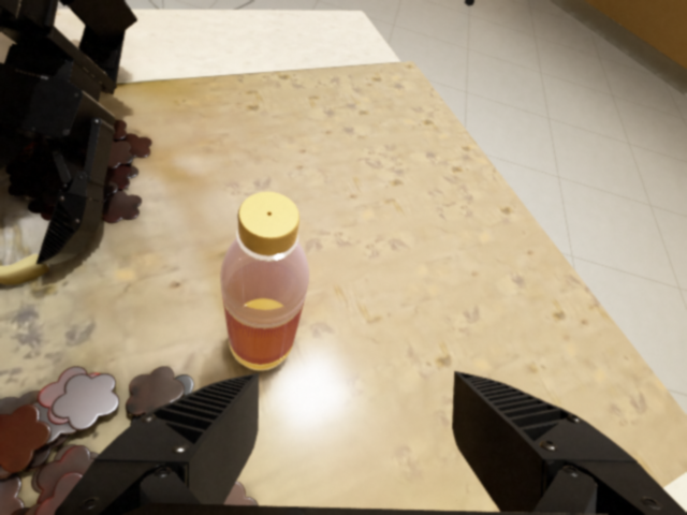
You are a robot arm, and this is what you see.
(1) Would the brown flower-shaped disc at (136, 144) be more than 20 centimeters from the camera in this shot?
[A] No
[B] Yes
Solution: [B] Yes
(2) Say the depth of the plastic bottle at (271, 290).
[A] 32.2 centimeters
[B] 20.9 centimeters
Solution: [B] 20.9 centimeters
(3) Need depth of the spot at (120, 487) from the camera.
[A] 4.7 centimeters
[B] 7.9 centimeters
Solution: [B] 7.9 centimeters
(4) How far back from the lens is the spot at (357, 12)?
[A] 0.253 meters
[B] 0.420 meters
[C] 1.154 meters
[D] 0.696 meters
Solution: [D] 0.696 meters
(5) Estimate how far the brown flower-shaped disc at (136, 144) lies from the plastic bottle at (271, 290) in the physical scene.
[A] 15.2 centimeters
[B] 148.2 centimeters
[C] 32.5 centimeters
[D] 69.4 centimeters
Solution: [C] 32.5 centimeters
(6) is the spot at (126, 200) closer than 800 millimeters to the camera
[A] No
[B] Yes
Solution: [B] Yes
